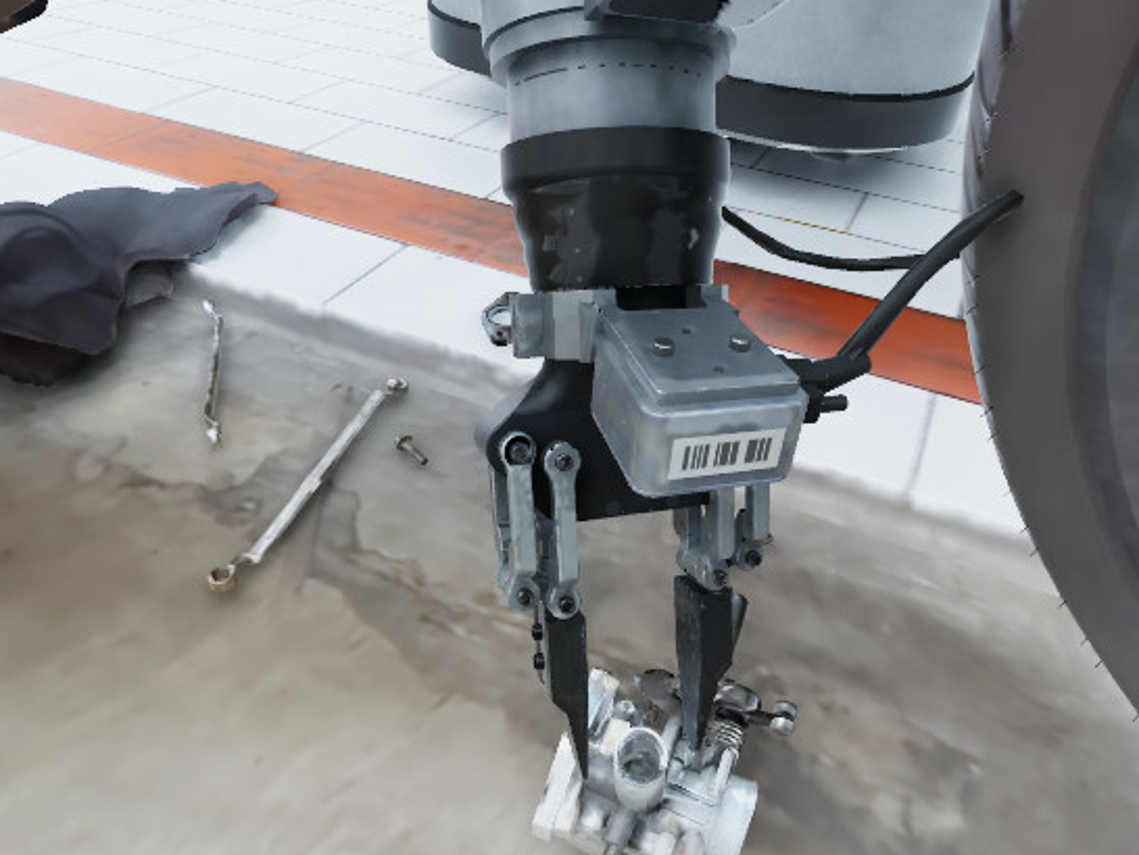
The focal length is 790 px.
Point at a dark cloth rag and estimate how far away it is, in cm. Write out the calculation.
Pixel: (65, 295)
Opposite edges: (3, 202), (66, 374)
Size in the image = sqrt((66 - 3)^2 + (374 - 202)^2) = 183 px
Physical size ≈ 13.0 cm
Depth = focal length * physical size / size in the image = 790 * 13.0 / 183 = 56.1 cm
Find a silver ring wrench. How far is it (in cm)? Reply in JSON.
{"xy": [247, 559], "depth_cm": 42.3}
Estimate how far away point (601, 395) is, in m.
0.199
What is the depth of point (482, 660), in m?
0.397
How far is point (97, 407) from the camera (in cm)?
52.6
